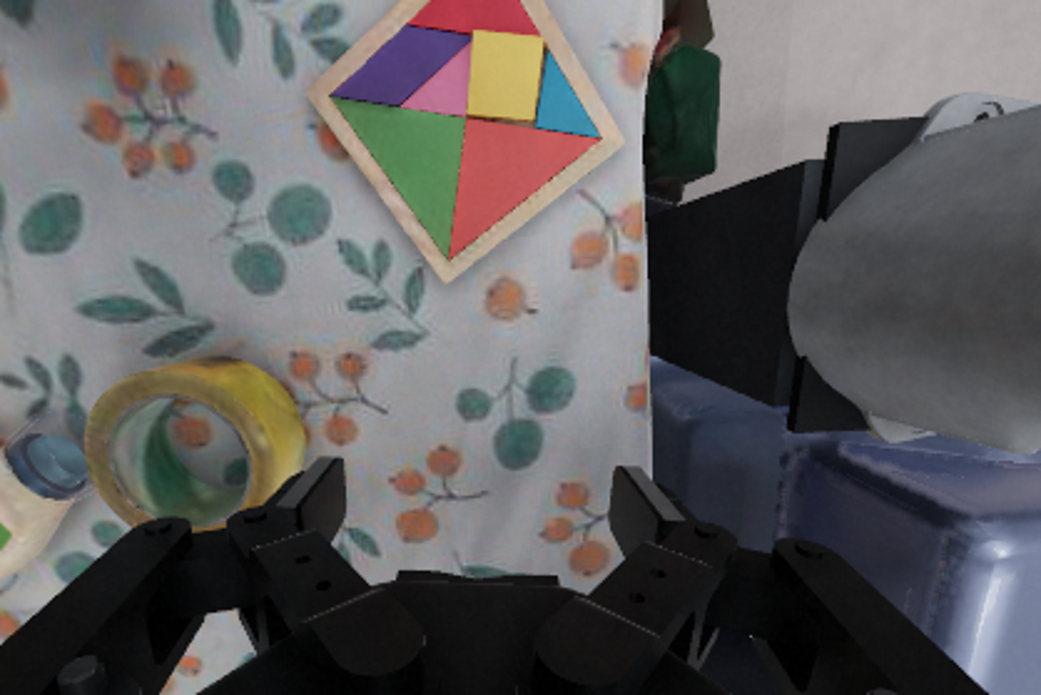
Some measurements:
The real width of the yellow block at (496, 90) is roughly 1.4in.
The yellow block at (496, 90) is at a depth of 9.4in.
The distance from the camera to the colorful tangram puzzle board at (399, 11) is 9.1in.
